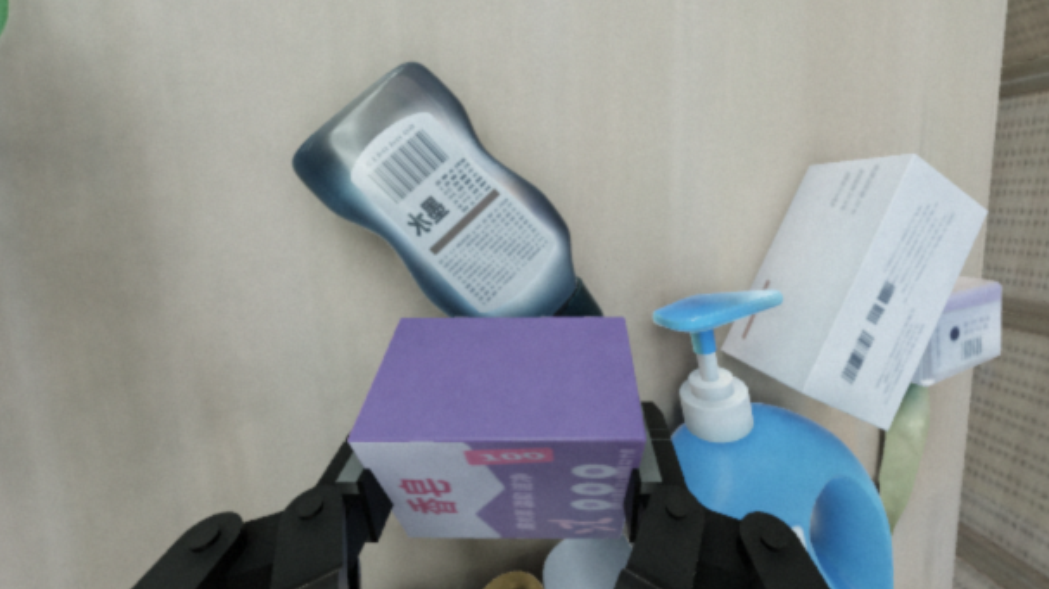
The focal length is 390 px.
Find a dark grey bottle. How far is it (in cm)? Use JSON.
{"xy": [422, 208], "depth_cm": 14.3}
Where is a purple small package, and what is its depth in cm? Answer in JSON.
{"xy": [438, 437], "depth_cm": 8.9}
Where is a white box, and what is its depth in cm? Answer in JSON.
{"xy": [837, 275], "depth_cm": 18.8}
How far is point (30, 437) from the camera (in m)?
0.148
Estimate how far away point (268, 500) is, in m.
0.173
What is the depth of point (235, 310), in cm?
16.2
